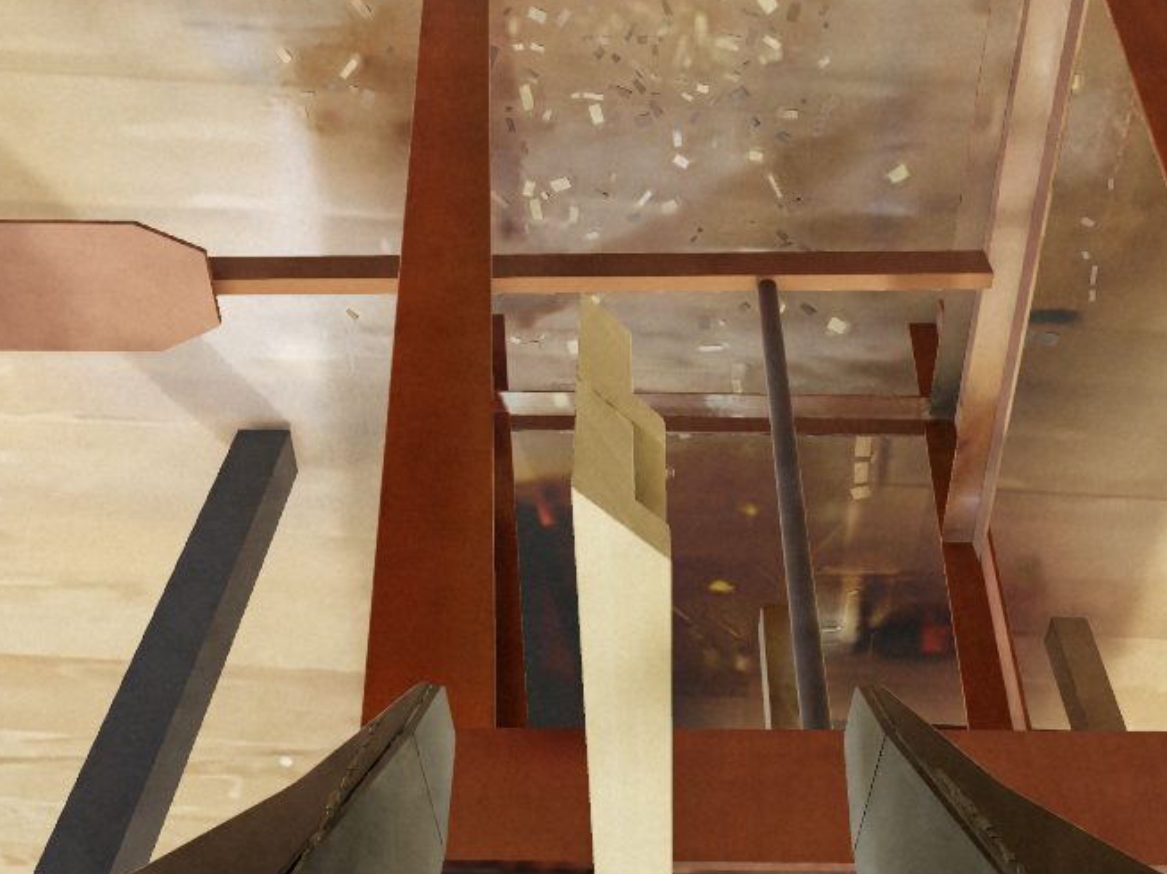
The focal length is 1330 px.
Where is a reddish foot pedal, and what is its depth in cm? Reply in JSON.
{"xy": [168, 291], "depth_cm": 78.0}
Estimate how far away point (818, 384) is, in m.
1.294
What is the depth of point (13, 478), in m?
1.391
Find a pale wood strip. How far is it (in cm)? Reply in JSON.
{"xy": [637, 801], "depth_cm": 17.1}
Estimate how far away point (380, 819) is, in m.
0.117
